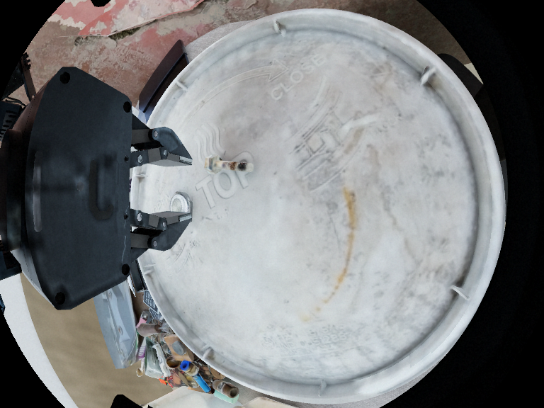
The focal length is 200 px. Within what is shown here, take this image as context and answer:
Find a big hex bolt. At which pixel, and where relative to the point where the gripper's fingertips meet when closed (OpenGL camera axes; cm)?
(216,161), offset (2.6, 2.9, -3.1)

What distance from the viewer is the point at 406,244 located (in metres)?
0.115

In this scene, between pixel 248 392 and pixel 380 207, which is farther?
pixel 248 392

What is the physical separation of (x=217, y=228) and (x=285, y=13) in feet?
0.793

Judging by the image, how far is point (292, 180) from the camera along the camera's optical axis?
0.533ft

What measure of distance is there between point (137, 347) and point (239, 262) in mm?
352

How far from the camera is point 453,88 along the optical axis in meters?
0.076

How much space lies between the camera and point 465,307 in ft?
0.245

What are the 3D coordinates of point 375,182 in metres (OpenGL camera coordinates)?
(0.073, 0.015, -0.127)

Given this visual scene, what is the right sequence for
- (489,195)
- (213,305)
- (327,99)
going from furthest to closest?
(213,305) → (327,99) → (489,195)

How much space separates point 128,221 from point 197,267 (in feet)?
0.547

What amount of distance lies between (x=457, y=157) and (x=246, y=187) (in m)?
0.180

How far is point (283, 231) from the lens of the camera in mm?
168

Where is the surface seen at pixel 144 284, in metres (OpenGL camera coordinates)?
(-0.205, -0.130, -0.260)

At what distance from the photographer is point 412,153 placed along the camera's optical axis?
0.366ft

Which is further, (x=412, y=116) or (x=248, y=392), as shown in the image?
(x=248, y=392)

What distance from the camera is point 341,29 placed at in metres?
0.125

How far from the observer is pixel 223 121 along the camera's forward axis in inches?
7.96
